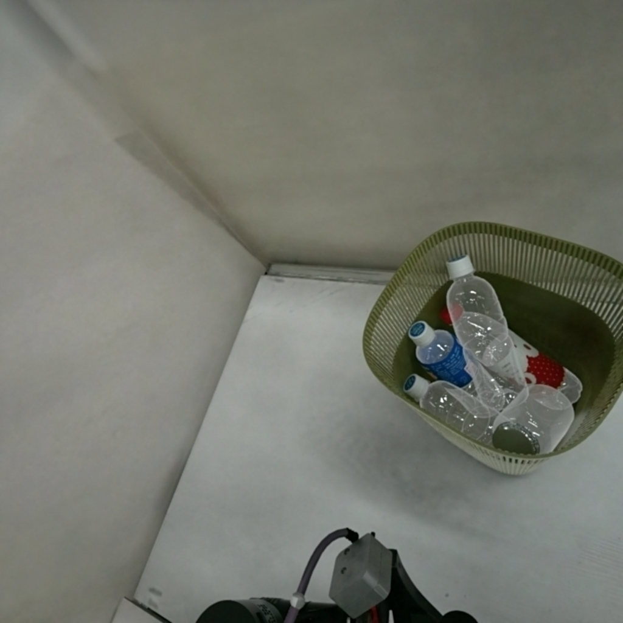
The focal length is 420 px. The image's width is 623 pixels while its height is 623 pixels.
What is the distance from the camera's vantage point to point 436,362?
0.58 metres

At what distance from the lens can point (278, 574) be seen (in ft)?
2.29

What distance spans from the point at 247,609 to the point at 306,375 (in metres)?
0.55

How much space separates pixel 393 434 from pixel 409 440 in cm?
3.0

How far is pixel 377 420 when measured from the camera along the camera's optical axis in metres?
0.75

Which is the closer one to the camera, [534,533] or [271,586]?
[534,533]

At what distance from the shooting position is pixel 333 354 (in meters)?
0.84

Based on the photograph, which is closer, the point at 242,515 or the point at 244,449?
the point at 242,515

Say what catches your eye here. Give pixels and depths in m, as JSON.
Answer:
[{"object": "olive green bin", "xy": [578, 341], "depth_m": 0.576}, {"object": "clear plastic bottle", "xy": [476, 297], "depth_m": 0.526}]

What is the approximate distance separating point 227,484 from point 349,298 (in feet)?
1.45

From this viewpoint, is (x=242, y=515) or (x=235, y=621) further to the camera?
(x=242, y=515)

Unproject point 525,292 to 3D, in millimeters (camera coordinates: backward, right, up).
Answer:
(-571, 292, 26)

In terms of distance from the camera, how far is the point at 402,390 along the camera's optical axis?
588 millimetres

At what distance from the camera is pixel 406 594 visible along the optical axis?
37.2 cm

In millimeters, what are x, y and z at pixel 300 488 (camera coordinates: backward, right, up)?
(-750, -20, -316)

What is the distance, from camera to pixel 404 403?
745mm

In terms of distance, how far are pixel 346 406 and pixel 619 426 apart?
42.1cm

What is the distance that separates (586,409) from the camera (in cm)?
49.1
